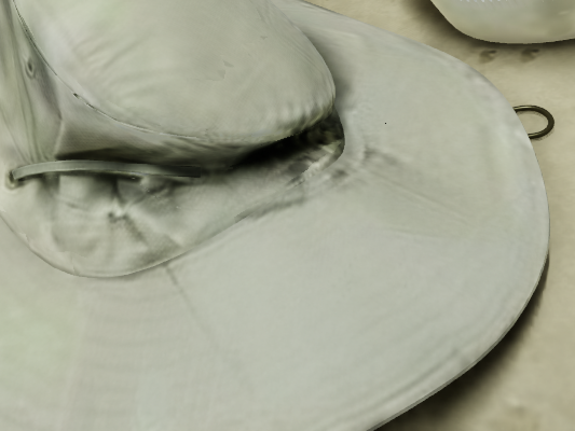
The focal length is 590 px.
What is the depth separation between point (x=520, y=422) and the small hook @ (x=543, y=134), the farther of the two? Around 8.1 cm
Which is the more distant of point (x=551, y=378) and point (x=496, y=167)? Point (x=496, y=167)
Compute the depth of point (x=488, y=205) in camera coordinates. Around 25.6 cm
